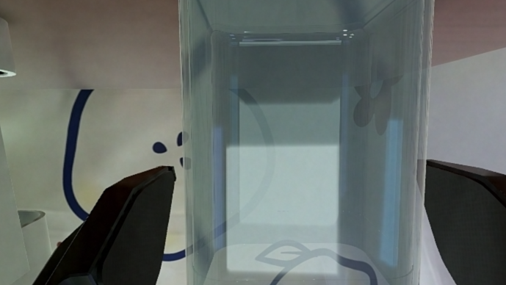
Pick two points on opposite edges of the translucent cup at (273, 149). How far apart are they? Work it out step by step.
Physical size ≈ 6.5 cm
Endpoints: (182, 150), (426, 148)
Apparent size = √((426 − 182)² + (150 − 148)²) = 244 px
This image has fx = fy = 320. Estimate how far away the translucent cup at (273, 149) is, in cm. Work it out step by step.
Depth = focal length × physical size ÷ apparent size = 320 × 6.5 ÷ 244 = 8.5 cm
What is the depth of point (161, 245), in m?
0.093
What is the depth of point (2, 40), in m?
0.118
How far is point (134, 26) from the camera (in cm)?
13.2
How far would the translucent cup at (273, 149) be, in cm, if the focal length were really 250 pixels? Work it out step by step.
Depth = focal length × physical size ÷ apparent size = 250 × 6.5 ÷ 244 = 6.7 cm
